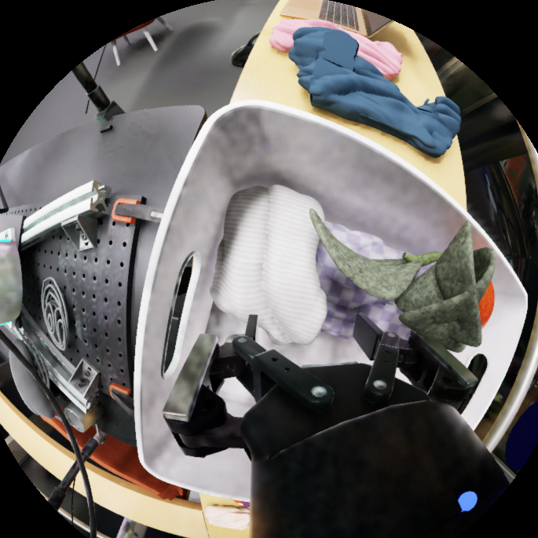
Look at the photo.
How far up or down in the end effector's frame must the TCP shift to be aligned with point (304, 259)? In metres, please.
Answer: Shift 0.049 metres up.
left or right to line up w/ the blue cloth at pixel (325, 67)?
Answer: Right.
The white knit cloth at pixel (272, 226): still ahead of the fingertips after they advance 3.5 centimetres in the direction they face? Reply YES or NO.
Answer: NO
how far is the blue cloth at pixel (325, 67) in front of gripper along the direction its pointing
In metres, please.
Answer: 0.088 metres in the pointing direction.
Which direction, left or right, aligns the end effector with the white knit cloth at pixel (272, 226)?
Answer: Pretty sure it's left.
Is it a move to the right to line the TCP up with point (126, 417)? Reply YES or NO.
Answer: NO
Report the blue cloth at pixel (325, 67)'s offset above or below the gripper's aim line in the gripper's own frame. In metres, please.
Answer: Move 0.326 metres up.
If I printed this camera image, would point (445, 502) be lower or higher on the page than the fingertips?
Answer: In the camera image, point (445, 502) appears lower than the fingertips.
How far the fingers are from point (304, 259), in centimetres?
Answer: 5.1 centimetres.
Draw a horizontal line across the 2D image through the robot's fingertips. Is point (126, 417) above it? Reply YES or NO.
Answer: NO.
